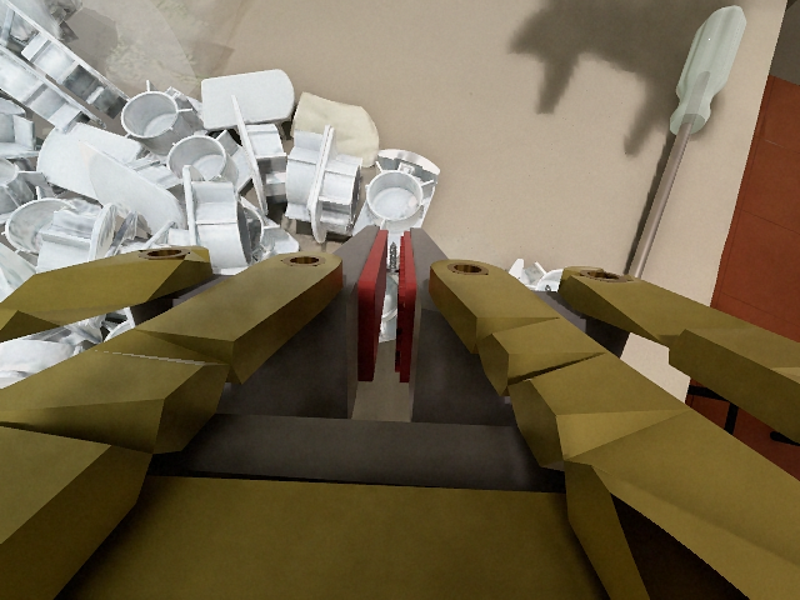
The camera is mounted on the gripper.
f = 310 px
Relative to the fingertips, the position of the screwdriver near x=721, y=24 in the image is higher.
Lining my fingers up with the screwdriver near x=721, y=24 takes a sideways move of 16.5 cm right.
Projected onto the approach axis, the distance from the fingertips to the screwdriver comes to 9.3 cm.
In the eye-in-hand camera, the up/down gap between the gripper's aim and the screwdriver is 9.8 cm up.
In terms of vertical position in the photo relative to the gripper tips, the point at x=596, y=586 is further down.
